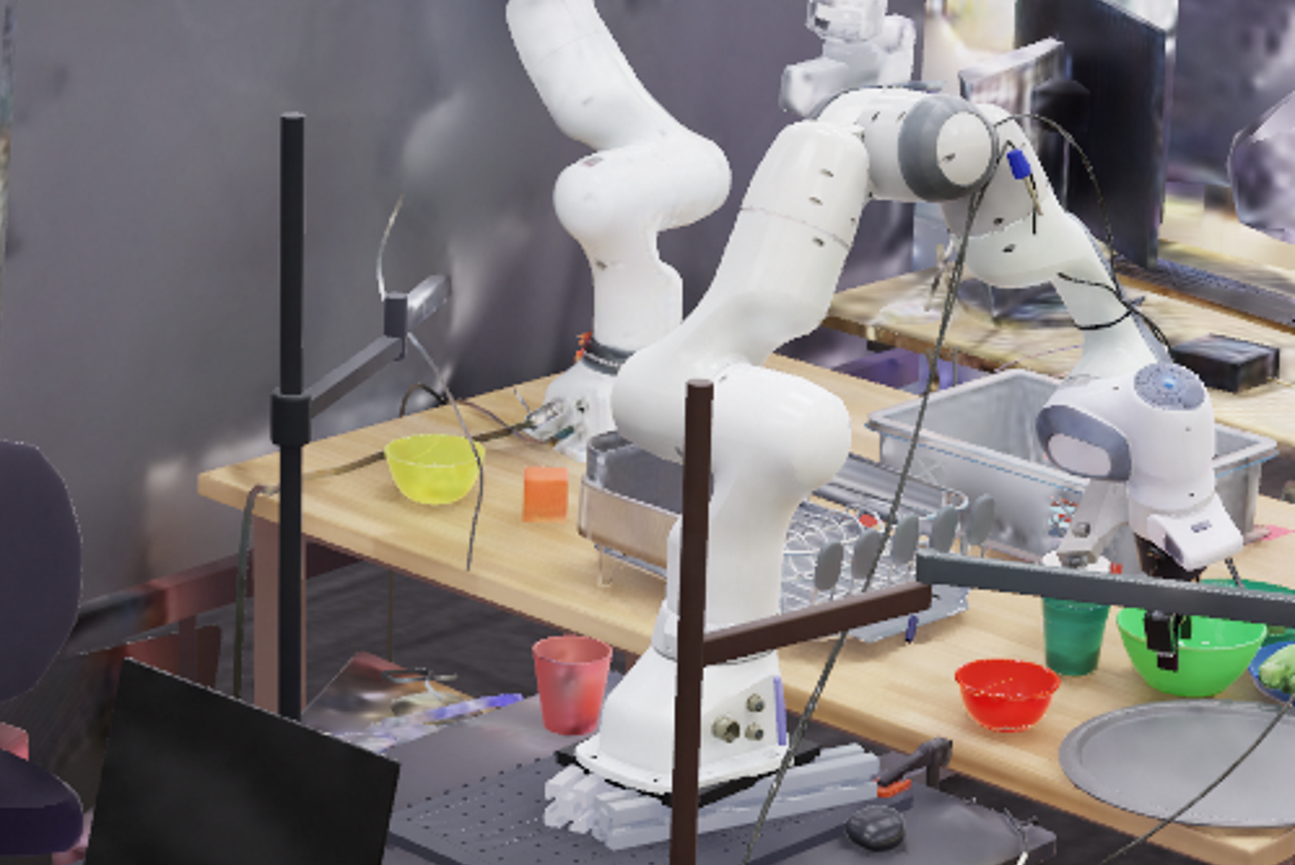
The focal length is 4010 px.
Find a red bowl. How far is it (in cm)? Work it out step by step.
Location: (992, 702)
Endpoints: (960, 694), (1053, 694)
Span in pixels = 1053 - 960 = 93 px
Real span ~ 9.5 cm
Distance = focal length * real span / span in pixels = 4010 * 9.5 / 93 = 409.6 cm
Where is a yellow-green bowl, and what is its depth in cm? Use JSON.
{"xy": [437, 461], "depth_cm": 492.2}
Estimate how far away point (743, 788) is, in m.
3.88
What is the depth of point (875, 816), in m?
3.88
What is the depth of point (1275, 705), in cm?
422.3
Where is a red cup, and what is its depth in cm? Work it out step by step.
Location: (567, 687)
Endpoints: (572, 636), (572, 734)
Span in pixels = 734 - 636 = 98 px
Real span ~ 10.8 cm
Distance = focal length * real span / span in pixels = 4010 * 10.8 / 98 = 441.9 cm
